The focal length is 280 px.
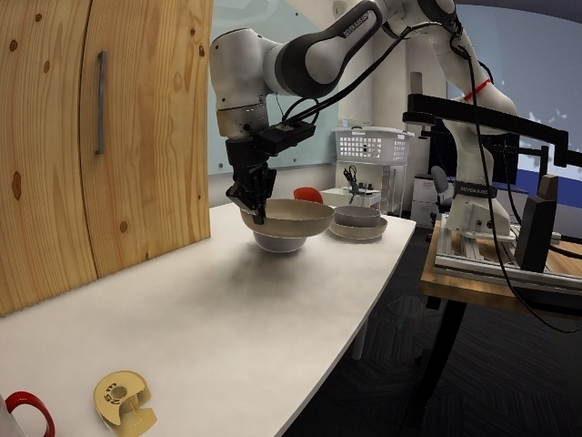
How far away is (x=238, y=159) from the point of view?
458mm

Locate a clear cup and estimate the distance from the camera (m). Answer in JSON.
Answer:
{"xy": [361, 188], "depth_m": 1.185}

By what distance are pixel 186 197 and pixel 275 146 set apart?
0.486 meters

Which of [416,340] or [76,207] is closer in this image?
[76,207]

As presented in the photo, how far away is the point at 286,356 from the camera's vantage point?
0.377m

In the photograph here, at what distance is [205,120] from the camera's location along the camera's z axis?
30.98 inches

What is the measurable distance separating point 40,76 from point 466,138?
1.025 meters

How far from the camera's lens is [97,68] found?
461mm

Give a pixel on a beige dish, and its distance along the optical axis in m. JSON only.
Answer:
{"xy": [290, 215], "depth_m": 0.732}

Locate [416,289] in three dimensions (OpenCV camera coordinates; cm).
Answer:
(97.5, 54.5, 197.9)

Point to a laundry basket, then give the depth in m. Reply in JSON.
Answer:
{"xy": [388, 151], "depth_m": 2.102}

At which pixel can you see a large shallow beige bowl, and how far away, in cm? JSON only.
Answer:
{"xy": [335, 229], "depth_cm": 90.8}

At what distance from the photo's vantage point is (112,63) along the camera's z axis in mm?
488

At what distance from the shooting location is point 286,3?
5.210ft

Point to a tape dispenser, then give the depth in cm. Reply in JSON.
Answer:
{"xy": [109, 399], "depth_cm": 23.3}

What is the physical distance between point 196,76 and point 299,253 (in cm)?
59.9

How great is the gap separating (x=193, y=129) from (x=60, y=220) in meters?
0.447

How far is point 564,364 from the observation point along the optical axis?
2.949 feet

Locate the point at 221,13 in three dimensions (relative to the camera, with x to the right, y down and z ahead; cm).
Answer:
(-35.7, -105.2, 114.4)

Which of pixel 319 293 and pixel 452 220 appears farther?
pixel 452 220

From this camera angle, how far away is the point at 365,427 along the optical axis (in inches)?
34.18
